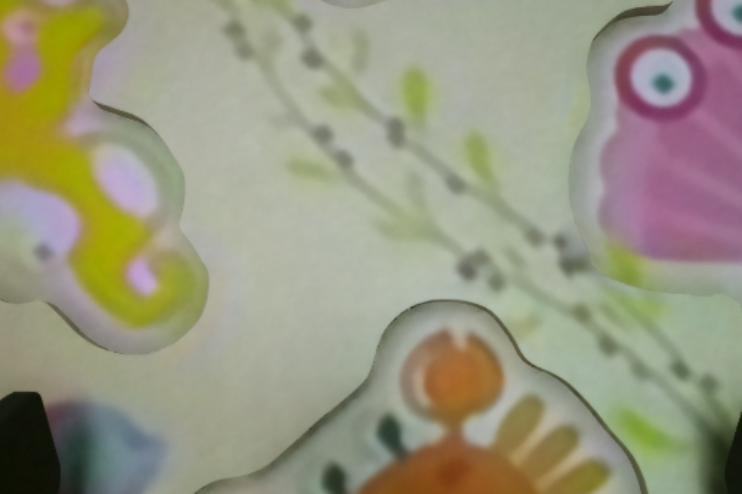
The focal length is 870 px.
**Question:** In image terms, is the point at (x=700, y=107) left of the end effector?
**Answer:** no

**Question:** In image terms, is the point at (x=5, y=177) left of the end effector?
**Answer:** yes

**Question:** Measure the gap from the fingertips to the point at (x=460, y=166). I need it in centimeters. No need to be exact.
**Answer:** 4

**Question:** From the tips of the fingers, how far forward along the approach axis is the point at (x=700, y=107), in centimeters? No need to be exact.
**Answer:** 4

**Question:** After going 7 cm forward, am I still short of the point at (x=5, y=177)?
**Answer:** no

